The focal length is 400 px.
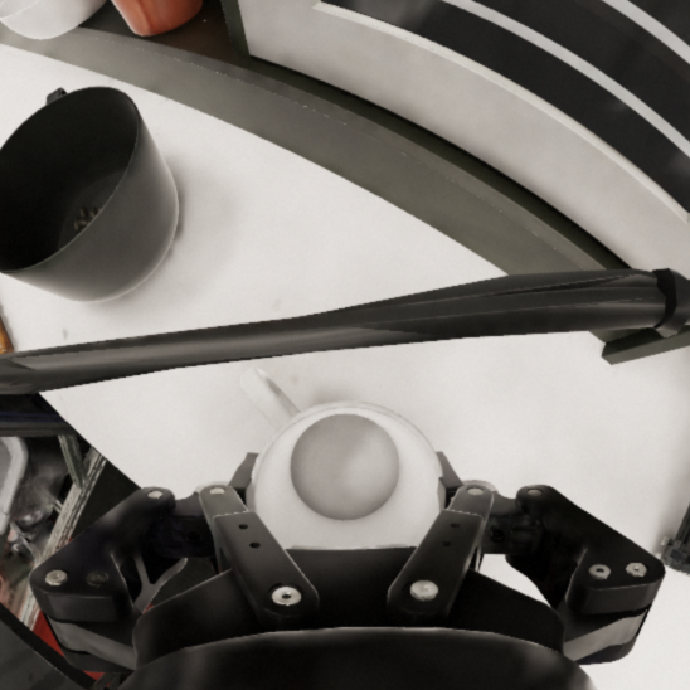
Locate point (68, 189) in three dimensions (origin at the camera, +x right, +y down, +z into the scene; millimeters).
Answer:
(-214, -118, 237)

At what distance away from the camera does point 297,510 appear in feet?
0.600

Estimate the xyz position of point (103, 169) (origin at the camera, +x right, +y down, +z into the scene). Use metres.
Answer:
(-0.187, -0.135, 0.245)

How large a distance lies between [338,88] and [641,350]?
0.775ft

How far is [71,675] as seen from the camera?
0.821ft

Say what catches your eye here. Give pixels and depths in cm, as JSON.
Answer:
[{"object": "black container", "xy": [84, 135], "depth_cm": 20.9}]

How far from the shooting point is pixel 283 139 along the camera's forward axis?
0.248 metres

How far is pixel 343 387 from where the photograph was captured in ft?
0.760

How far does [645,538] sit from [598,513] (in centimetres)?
6.0

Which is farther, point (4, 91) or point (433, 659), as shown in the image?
point (4, 91)

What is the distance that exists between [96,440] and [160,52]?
26.9cm

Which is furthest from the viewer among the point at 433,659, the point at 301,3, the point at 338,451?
the point at 338,451

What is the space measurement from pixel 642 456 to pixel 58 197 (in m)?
0.480

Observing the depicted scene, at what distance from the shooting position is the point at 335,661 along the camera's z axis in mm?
28

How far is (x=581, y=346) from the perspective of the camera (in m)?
0.239

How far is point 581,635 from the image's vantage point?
0.055 meters

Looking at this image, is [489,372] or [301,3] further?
[489,372]

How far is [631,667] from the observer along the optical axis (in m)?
0.192
